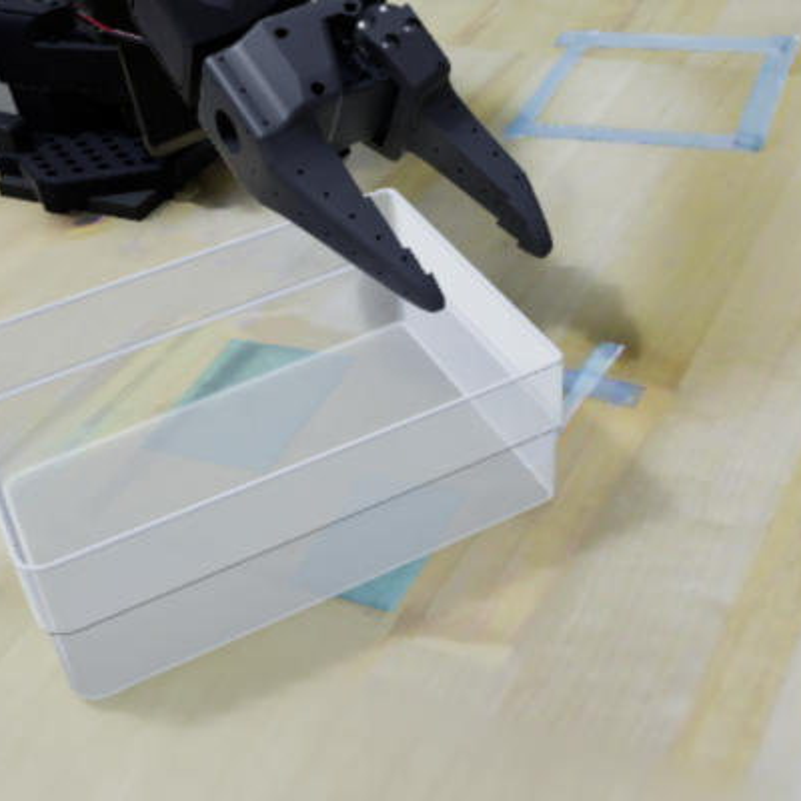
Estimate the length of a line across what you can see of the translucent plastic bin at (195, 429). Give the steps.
True size ~ 17.9 cm
Edges: (0, 527), (544, 335)
Size in pixels = sqrt((544 - 0)**2 + (527 - 335)**2) = 577 px
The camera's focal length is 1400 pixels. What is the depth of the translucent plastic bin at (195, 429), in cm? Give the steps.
Depth = focal length * true size / size in pixels = 1400 * 17.9 / 577 = 43.4 cm
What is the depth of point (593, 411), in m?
0.44
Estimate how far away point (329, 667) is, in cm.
37.2
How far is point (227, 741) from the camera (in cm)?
35.6
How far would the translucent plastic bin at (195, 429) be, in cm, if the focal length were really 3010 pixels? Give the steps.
Depth = focal length * true size / size in pixels = 3010 * 17.9 / 577 = 93.4 cm
